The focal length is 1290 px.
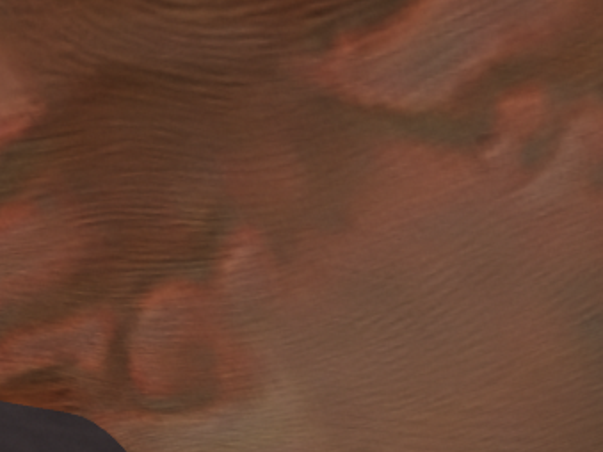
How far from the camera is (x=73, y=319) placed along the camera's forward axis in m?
0.277

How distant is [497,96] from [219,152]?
0.051 m

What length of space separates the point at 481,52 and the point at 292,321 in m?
0.086

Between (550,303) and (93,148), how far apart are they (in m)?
0.098

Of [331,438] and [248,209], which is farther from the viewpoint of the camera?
[331,438]

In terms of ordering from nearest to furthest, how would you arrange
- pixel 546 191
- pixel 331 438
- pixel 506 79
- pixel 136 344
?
1. pixel 506 79
2. pixel 546 191
3. pixel 136 344
4. pixel 331 438

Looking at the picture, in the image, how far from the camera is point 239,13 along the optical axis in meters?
0.209

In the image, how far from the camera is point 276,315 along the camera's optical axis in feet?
0.900

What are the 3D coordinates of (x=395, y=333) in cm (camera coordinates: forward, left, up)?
(27.6, -2.0, -2.3)

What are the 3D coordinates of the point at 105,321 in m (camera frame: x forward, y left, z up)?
(0.278, 0.042, -0.020)

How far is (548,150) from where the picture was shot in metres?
0.229

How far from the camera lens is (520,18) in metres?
0.206

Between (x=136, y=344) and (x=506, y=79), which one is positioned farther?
(x=136, y=344)

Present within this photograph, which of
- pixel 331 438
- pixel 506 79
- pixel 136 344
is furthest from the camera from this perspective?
pixel 331 438

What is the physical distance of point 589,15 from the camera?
0.204m

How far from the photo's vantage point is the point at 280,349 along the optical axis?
28.4 cm

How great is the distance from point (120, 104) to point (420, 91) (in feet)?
0.171

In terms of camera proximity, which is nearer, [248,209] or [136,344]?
[248,209]

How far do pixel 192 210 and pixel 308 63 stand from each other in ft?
0.148

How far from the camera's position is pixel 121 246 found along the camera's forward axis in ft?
0.844

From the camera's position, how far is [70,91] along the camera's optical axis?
0.224 m

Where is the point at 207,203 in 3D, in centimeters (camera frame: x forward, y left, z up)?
(24.6, 1.8, 0.4)
